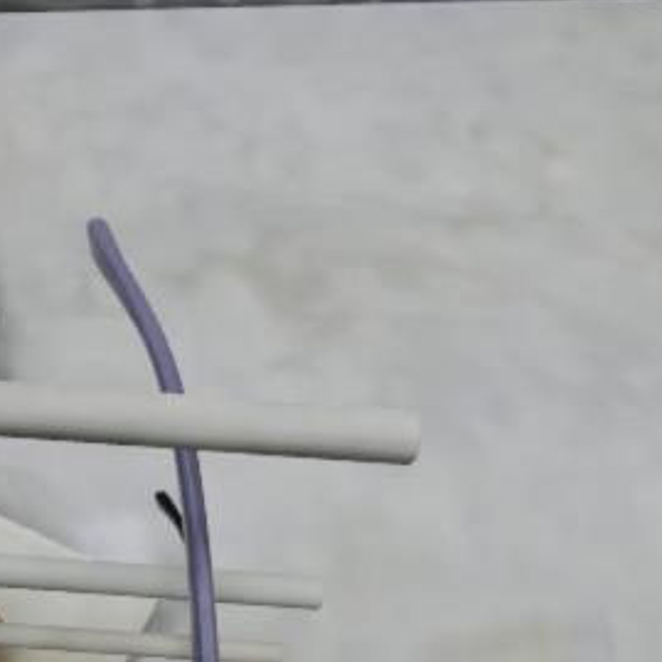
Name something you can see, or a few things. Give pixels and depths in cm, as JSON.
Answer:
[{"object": "purple sunglasses", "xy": [200, 655], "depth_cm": 8.9}]

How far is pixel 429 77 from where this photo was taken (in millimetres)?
435

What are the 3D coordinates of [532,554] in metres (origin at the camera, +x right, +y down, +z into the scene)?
(0.073, 0.085, 0.291)

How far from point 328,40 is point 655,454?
0.878ft

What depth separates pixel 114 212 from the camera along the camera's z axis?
346 mm

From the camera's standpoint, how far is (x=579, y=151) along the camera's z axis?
0.421 meters

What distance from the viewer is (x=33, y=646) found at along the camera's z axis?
0.578 ft

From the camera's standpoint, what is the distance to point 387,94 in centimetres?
42.2

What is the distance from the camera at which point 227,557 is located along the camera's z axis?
0.875 feet

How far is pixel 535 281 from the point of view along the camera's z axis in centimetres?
36.7

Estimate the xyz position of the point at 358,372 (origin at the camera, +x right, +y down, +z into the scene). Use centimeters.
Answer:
(0.9, 1.9, 32.2)

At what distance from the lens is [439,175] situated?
395 mm

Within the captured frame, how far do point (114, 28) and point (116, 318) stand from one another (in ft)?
0.607

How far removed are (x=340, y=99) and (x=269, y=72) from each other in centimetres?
4.0
